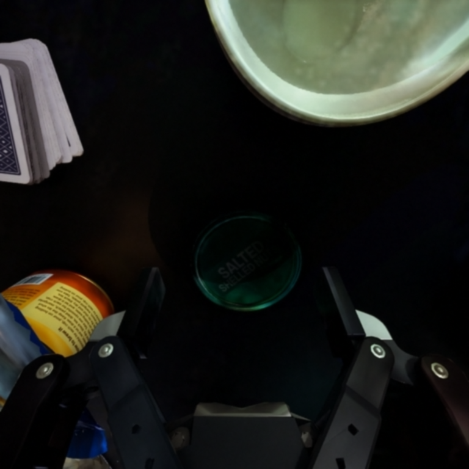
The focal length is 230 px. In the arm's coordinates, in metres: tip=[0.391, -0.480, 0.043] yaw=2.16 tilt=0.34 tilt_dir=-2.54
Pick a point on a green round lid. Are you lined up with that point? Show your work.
Green round lid: pixel (242, 262)
Spot straight below the gripper: (238, 237)
Offset right in the picture ≈ 0.003 m
Offset up in the picture ≈ -0.021 m
Picture right, in the arm's axes = (cos(yaw), sin(yaw)) = (cos(2.16), sin(2.16)) = (-0.556, 0.831)
Picture up, in the arm's axes = (-sin(yaw), cos(yaw)) = (-0.831, -0.556)
Move = offset right · picture right + offset up · picture up = 0.003 · (-0.556, 0.831) + (-0.021) · (-0.831, -0.556) = (0.016, 0.014) m
Goal = tip + move = (0.391, -0.480) + (0.016, 0.014) = (0.407, -0.466) m
Distance to move = √(0.016² + 0.014²) = 0.021 m
Lined up (within 0.02 m)? 0.021 ≥ 0.02, so no
